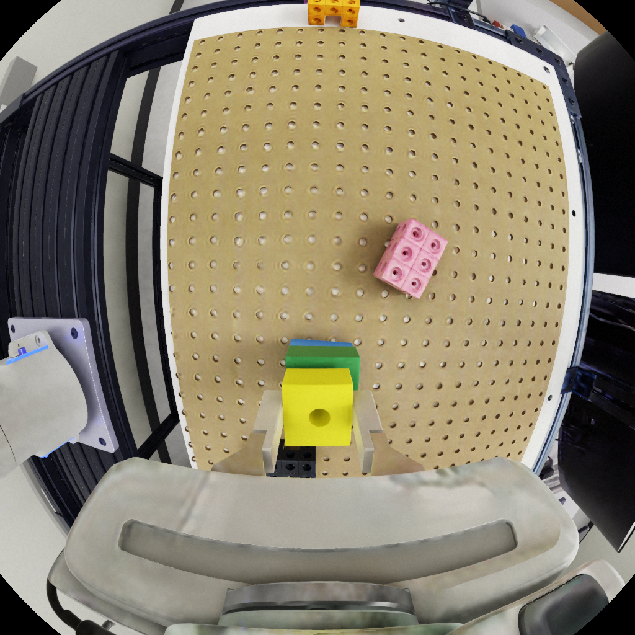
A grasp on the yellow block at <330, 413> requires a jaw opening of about 5 cm.
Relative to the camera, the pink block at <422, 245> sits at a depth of 23 cm.
